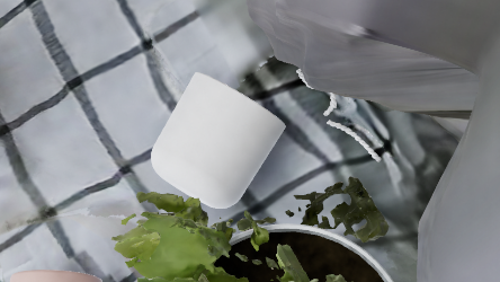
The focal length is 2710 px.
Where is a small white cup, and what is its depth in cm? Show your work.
Position in the image: (195, 150)
Edge pixels: (184, 192), (243, 94)
Apparent size = sqrt((243 - 184)^2 + (192 - 94)^2) = 114 px
Actual size: about 7.2 cm
Distance = focal length * actual size / apparent size = 2710 * 7.2 / 114 = 171.2 cm
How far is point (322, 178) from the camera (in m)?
1.734
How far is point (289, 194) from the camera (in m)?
1.737
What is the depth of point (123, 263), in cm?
173.8
